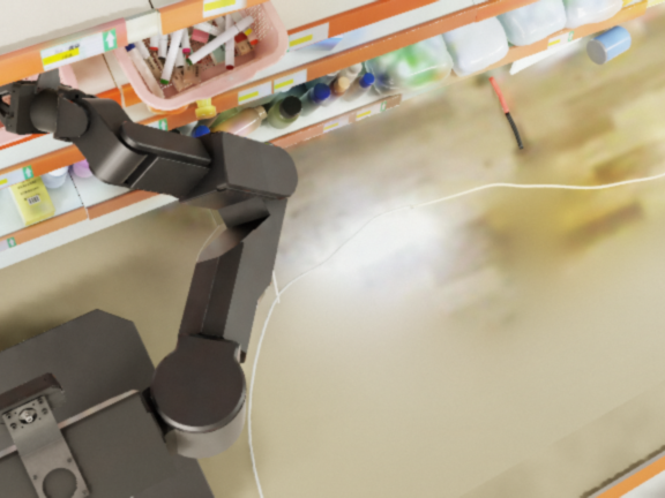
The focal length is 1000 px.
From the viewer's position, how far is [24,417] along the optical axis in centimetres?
115.6

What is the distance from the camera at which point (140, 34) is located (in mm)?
1268

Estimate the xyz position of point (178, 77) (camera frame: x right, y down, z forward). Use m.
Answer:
(-0.245, -0.273, 1.608)

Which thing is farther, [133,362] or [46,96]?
[133,362]

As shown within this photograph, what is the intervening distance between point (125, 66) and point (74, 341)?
93.4 centimetres

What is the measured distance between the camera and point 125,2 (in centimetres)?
125.4

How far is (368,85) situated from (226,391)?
144.4 centimetres

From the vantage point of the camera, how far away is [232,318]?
135.2 cm

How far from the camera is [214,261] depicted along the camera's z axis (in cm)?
138.9

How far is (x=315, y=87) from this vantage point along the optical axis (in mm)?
2499

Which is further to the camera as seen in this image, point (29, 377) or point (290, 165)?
point (29, 377)

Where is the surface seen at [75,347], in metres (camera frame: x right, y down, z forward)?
(-0.575, 0.221, 2.268)

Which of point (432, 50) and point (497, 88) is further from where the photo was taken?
point (497, 88)

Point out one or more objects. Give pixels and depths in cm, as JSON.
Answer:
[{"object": "bottle", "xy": [320, 93], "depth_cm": 250.0}, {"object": "white marker", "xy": [151, 84], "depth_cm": 157.8}]

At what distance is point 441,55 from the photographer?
267.3 cm

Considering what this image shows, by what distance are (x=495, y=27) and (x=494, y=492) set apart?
1307 mm

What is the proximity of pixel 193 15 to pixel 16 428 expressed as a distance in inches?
21.66

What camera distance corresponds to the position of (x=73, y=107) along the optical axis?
1284 mm
